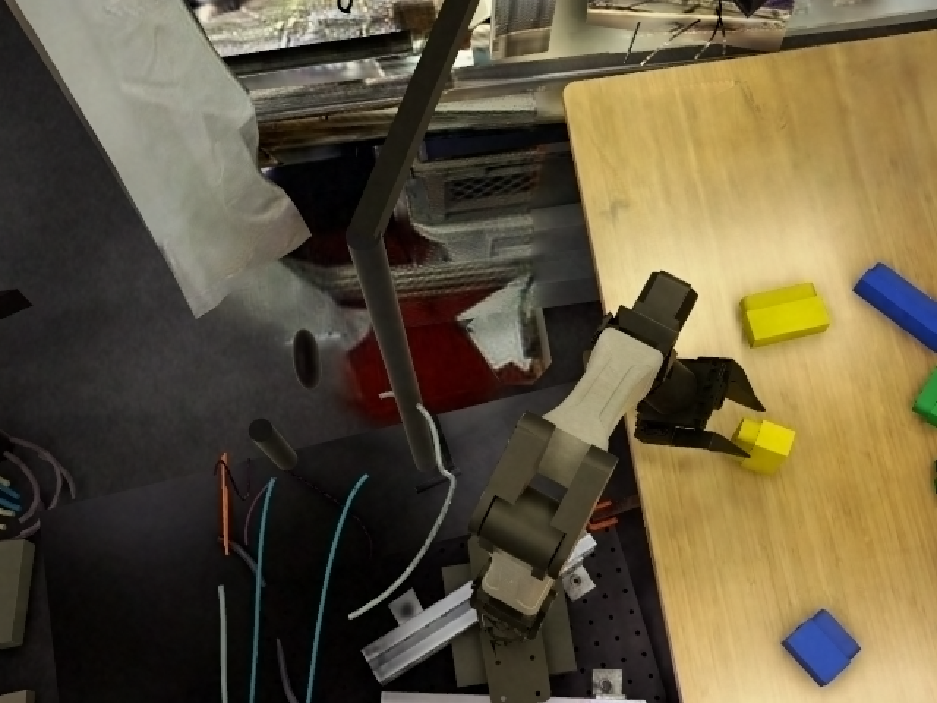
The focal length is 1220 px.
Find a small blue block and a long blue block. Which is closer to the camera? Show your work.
Small blue block: at (824, 658), depth ~ 135.1 cm
Long blue block: at (908, 300), depth ~ 148.8 cm
Depths: 135.1 < 148.8
Closer to the camera: small blue block
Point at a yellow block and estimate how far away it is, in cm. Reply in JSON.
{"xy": [756, 441], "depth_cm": 137.1}
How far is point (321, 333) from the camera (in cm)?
237.1
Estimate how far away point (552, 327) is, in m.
2.359
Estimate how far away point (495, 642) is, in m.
1.412
